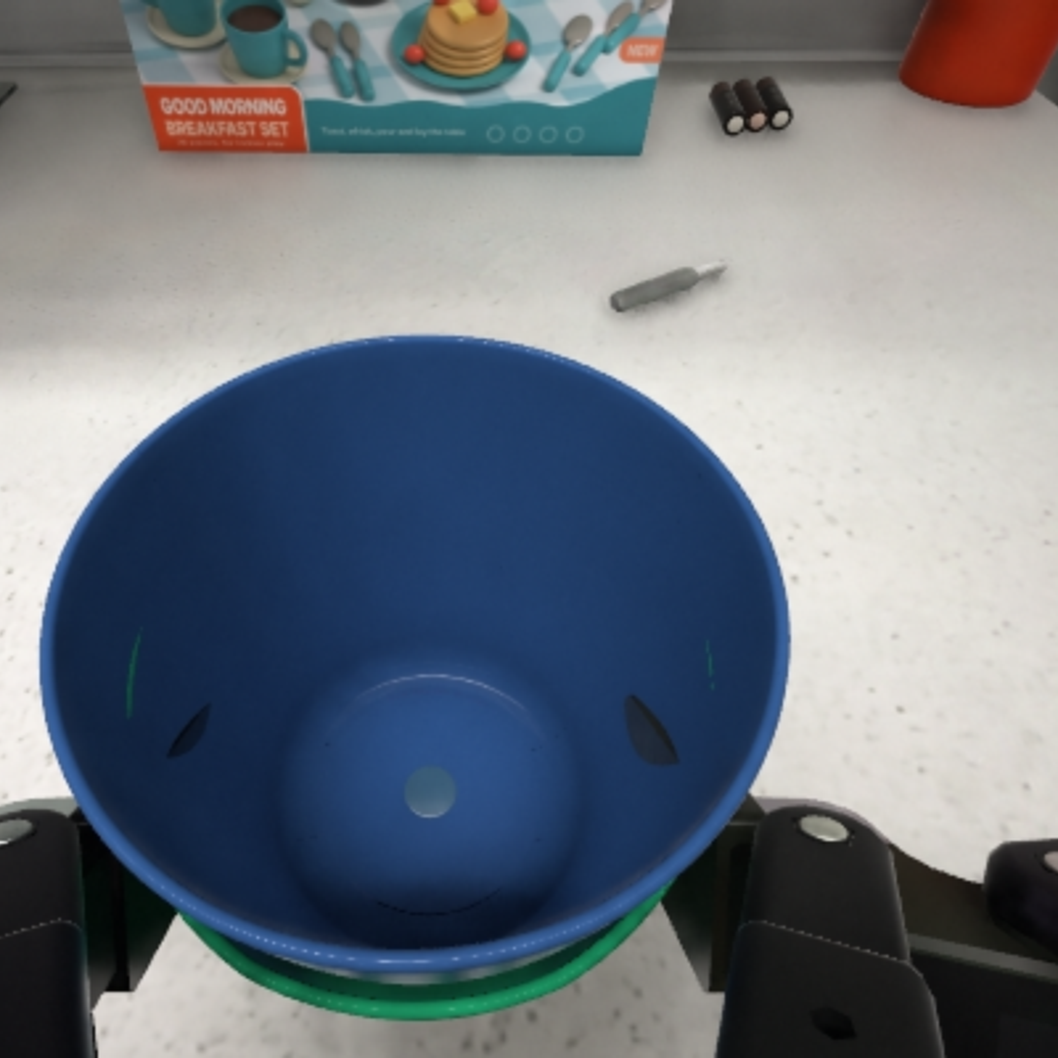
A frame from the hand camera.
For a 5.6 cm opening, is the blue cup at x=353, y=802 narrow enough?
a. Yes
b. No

b.

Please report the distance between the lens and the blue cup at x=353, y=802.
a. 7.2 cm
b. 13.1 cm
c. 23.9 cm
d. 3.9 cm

b.

